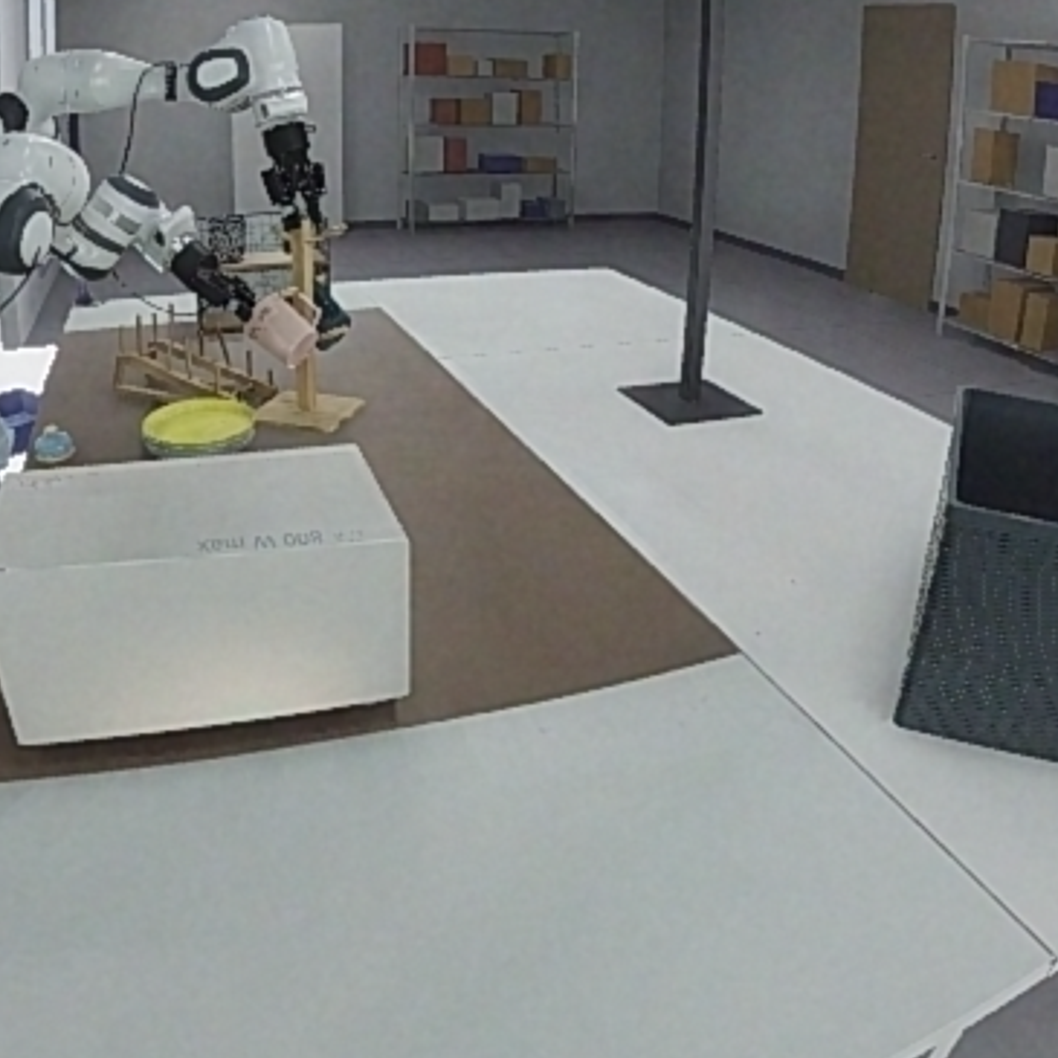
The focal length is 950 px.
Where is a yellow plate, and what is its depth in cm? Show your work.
Location: (218, 415)
Edge pixels: (142, 424), (255, 424)
Size in the image = 255 - 142 = 113 px
Physical size ~ 18.7 cm
Distance = focal length * physical size / size in the image = 950 * 18.7 / 113 = 157.2 cm
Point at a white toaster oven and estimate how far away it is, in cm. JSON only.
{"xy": [100, 647], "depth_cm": 72.7}
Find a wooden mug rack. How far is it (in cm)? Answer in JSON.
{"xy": [282, 413], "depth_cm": 159.5}
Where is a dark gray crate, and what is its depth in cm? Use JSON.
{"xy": [1044, 607], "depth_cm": 70.9}
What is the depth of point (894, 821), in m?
0.691
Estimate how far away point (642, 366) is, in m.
1.916
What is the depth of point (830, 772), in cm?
75.9
